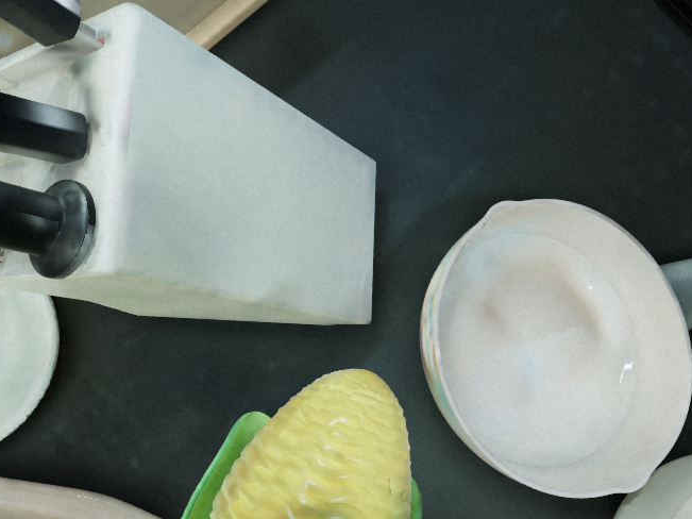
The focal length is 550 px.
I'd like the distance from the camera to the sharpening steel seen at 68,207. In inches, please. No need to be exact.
Maybe 5 inches.
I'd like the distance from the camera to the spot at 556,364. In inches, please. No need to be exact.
Maybe 10 inches.
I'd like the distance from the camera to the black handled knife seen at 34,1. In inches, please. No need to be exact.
Maybe 5 inches.
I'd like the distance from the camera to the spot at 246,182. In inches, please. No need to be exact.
Maybe 7 inches.
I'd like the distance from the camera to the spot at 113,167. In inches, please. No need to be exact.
Maybe 5 inches.
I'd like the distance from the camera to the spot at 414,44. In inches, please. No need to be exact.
Maybe 11 inches.
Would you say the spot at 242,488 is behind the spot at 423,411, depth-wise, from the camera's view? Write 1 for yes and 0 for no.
0
